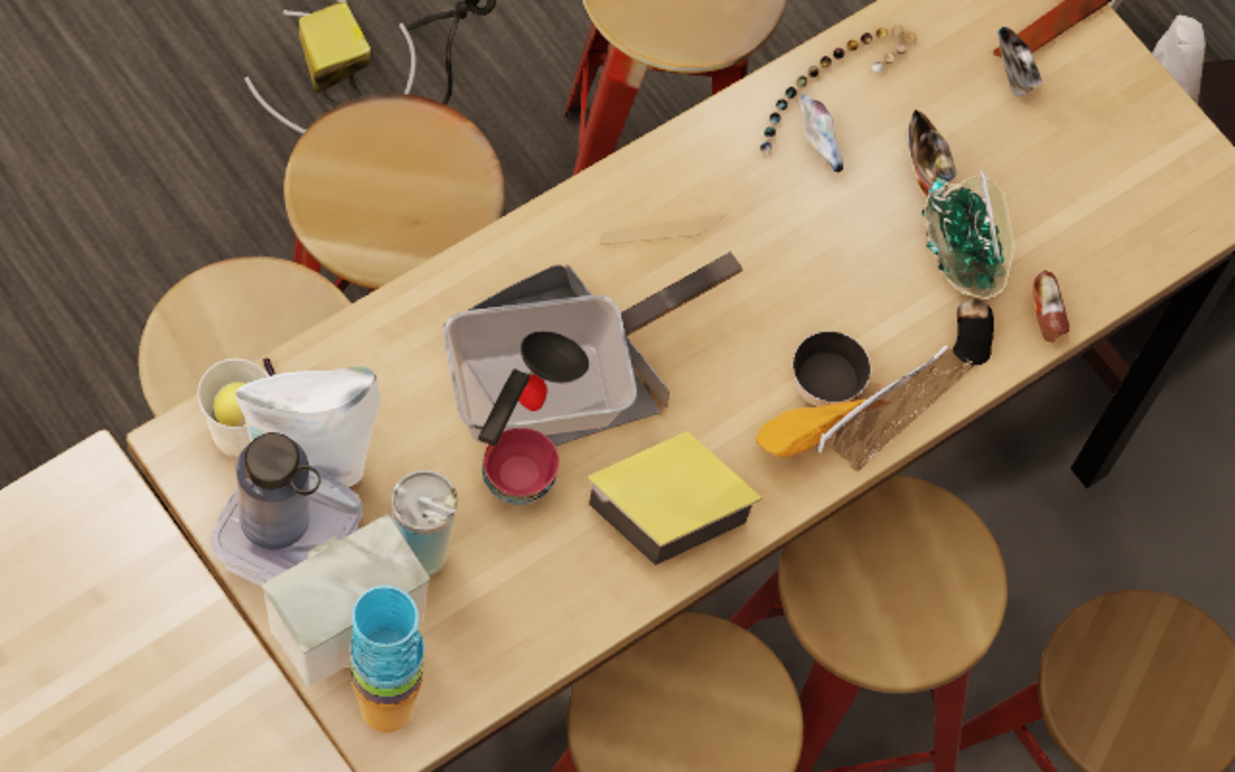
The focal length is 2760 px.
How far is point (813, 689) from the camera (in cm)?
409.6
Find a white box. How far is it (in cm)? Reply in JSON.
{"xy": [325, 653], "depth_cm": 337.6}
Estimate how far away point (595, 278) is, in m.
3.813
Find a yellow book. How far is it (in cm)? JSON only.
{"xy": [666, 487], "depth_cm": 358.9}
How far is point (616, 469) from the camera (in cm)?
359.3
